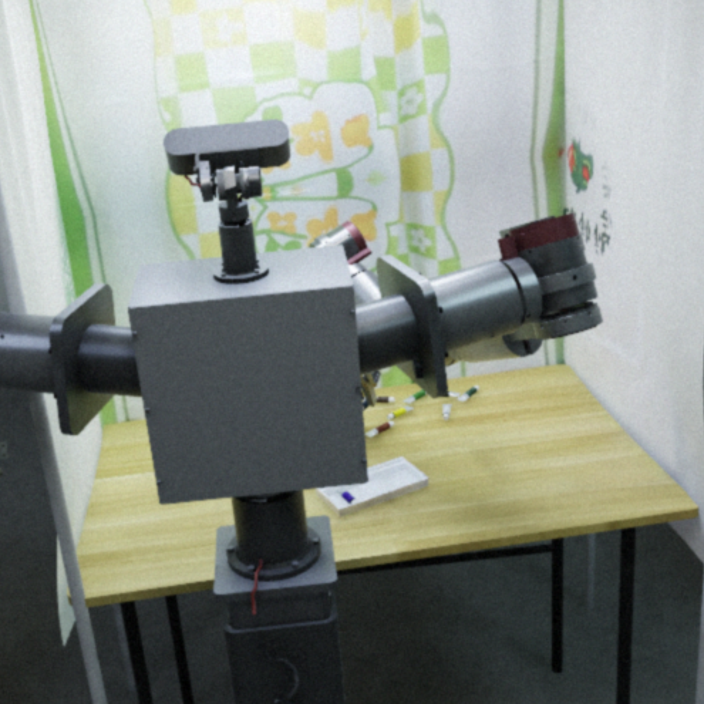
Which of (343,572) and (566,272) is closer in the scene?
(566,272)

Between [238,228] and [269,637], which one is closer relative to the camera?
[238,228]

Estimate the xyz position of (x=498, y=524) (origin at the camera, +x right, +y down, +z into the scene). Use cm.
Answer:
(24.1, 28.3, 177.0)

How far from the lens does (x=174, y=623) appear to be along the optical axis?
236.1cm

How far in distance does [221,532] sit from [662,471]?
0.797 metres

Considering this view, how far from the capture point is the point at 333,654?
1.509 metres

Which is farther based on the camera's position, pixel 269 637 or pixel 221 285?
pixel 269 637

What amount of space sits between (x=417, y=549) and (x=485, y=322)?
0.482 meters

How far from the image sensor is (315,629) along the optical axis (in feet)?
4.878

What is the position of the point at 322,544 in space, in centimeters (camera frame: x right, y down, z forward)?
(-4.3, 27.5, 153.8)

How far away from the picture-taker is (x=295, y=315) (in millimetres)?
1296

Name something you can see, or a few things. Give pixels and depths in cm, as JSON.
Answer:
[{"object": "white plastic storage tray", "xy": [394, 482], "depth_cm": 190.5}]

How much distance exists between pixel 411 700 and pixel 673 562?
0.859 metres

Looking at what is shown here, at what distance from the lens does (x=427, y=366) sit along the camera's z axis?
54.40 inches

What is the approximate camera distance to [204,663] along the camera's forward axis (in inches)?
103.40

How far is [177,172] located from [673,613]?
189.8cm

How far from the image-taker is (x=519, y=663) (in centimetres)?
255.1

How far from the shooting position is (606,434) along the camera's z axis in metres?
2.019
